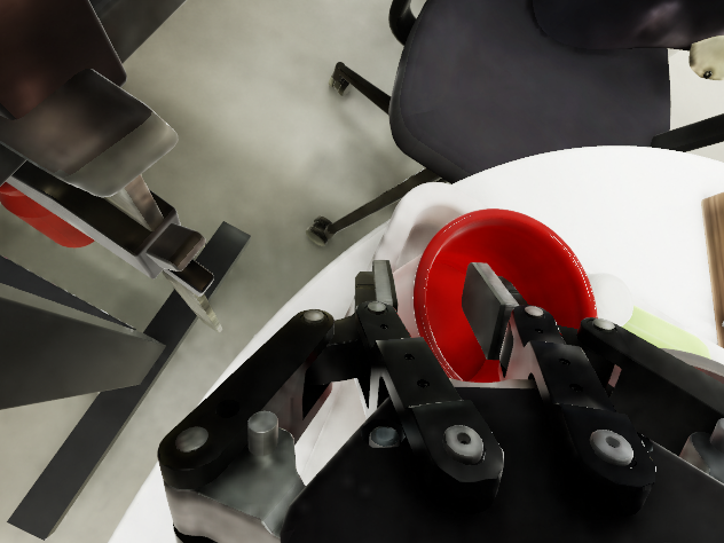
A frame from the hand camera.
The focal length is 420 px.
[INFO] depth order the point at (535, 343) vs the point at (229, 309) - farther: point at (229, 309)
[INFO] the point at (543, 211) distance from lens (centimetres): 30
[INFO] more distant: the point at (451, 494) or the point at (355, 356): point at (355, 356)
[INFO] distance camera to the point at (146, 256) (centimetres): 13
